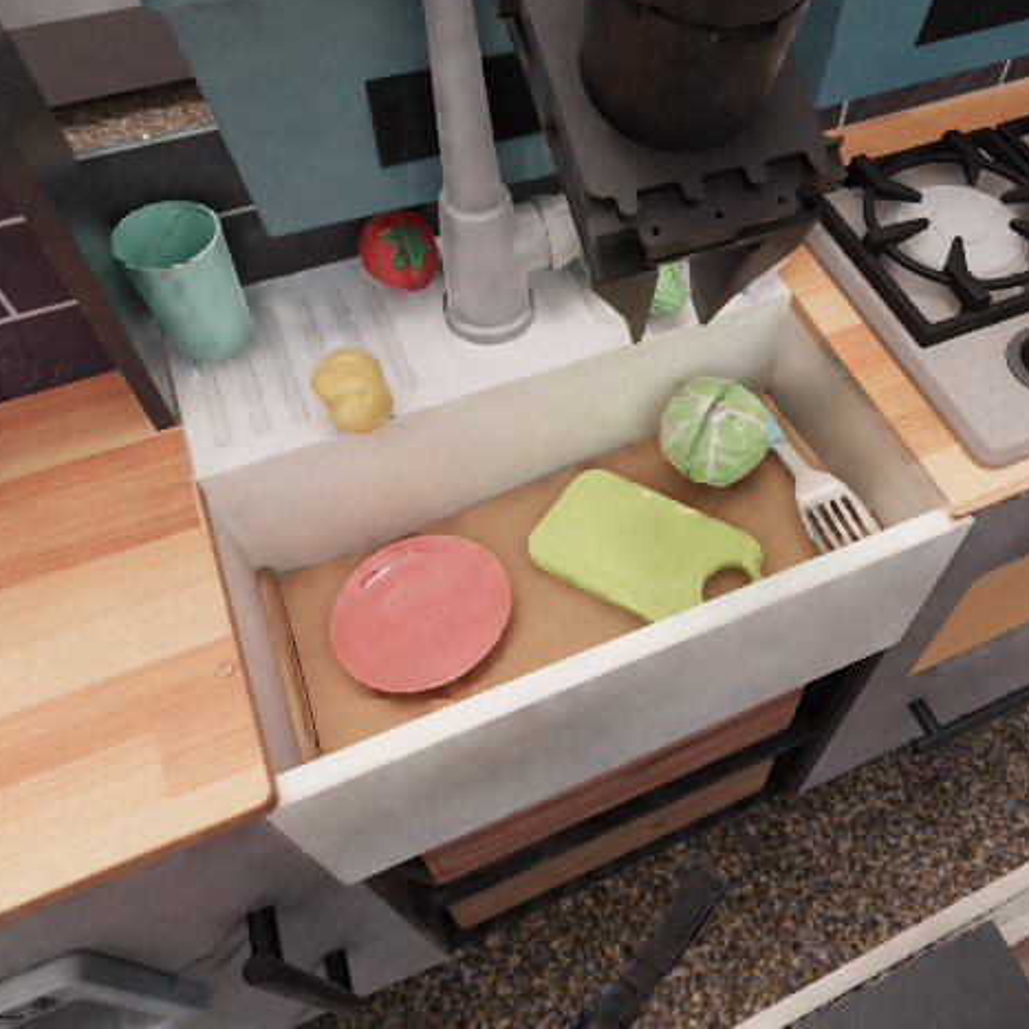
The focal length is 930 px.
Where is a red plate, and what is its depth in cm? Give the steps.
Pixel: (406, 600)
Opposite edges: (332, 613), (508, 613)
Span in pixels = 508 - 332 = 176 px
Actual span ≈ 9.4 cm
Distance = focal length · actual span / span in pixels = 930 · 9.4 / 176 = 49.7 cm
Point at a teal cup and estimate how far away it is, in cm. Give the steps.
Pixel: (188, 307)
Opposite edges: (150, 307), (228, 250)
Span in pixels = √((228 - 150)² + (307 - 250)²) = 97 px
Actual span ≈ 4.5 cm
Distance = focal length · actual span / span in pixels = 930 · 4.5 / 97 = 43.1 cm
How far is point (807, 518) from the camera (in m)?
0.512
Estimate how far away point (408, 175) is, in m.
0.446
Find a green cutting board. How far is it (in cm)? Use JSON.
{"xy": [640, 527], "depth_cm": 52.0}
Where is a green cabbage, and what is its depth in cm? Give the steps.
Pixel: (723, 441)
Opposite edges: (677, 469), (752, 394)
Span in pixels = √((752 - 677)² + (469 - 394)²) = 106 px
Actual span ≈ 5.8 cm
Distance = focal length · actual span / span in pixels = 930 · 5.8 / 106 = 50.9 cm
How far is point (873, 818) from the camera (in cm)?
88.2
